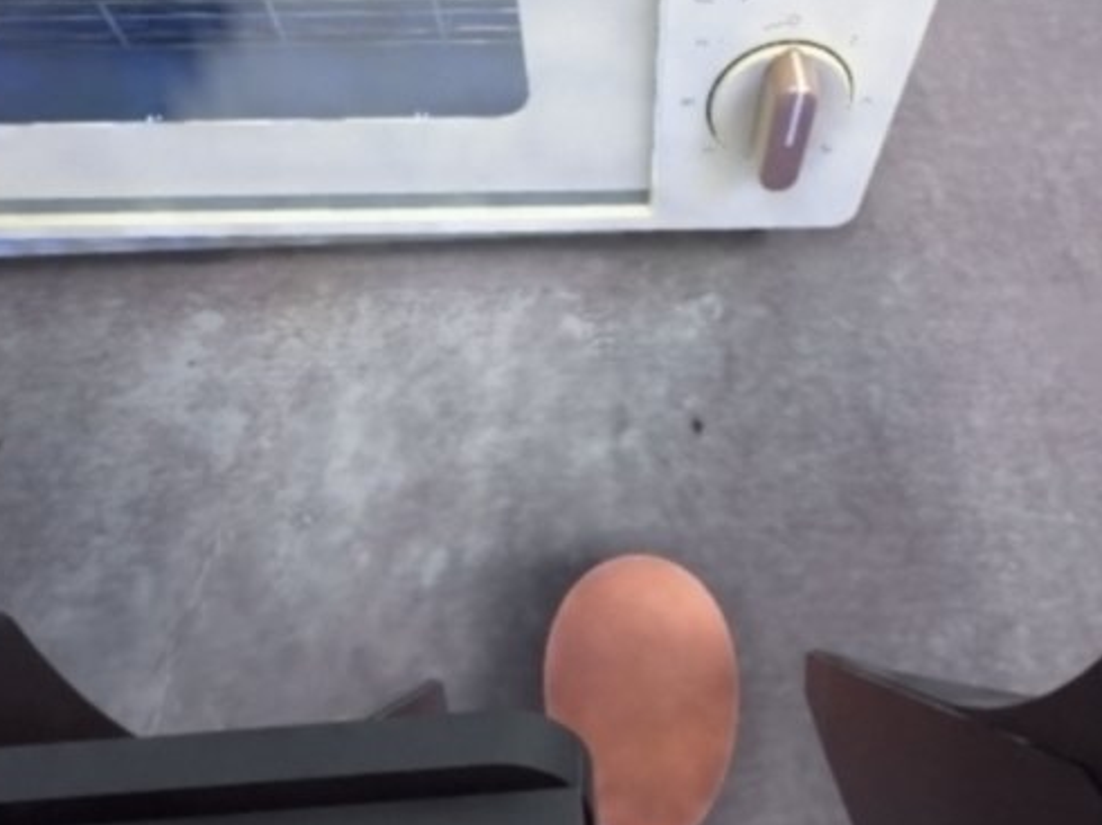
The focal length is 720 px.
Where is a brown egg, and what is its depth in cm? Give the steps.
Position in the image: (657, 641)
Edge pixels: (547, 703), (737, 703)
Size in pixels = 737 − 547 = 190 px
Physical size ≈ 3.9 cm
Depth = focal length × physical size ÷ size in pixels = 720 × 3.9 ÷ 190 = 14.8 cm
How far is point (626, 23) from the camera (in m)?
0.18
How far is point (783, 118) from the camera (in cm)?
17.4
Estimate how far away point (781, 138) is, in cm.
17.9
